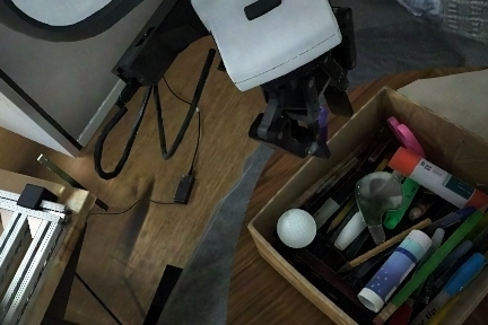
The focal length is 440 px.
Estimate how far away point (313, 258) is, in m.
0.472
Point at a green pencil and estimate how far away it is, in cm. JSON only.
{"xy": [467, 226], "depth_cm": 44.9}
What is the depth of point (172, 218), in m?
1.666
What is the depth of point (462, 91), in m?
0.589
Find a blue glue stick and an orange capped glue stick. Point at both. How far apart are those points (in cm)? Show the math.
Blue glue stick: pixel (372, 290), depth ~ 42.4 cm
Orange capped glue stick: pixel (459, 193), depth ~ 46.9 cm
Difference in the image plane ~ 14.1 cm
Depth difference = 46.9 - 42.4 = 4.5 cm
Total distance = sqrt(difference in the image plane**2 + depth difference**2) = sqrt(14.1**2 + 4.5**2) = 14.8 cm
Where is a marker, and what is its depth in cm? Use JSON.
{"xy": [442, 298], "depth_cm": 43.4}
